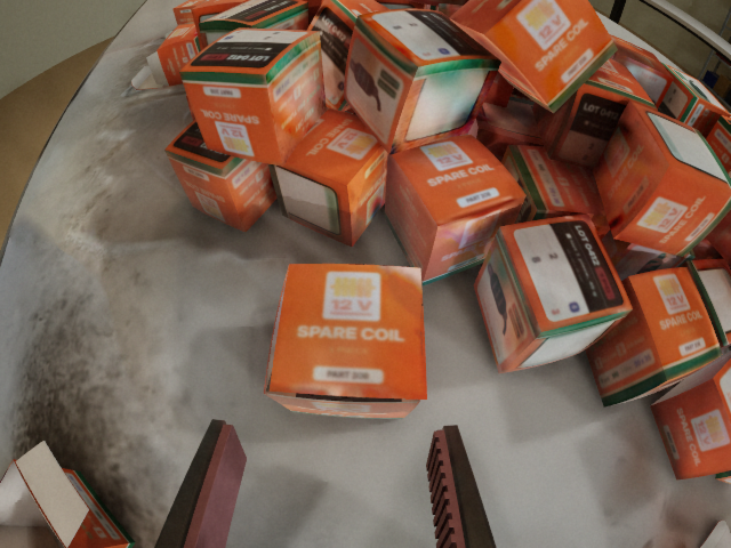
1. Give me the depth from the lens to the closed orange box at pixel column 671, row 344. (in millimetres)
108 millimetres
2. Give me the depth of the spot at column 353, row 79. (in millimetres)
154 millimetres
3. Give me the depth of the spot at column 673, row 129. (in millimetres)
110 millimetres
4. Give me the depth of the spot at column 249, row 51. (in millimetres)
127 millimetres
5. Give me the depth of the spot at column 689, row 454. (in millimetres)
109 millimetres
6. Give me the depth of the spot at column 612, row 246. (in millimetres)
155 millimetres
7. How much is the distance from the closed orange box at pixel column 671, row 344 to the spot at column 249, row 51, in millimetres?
216 millimetres
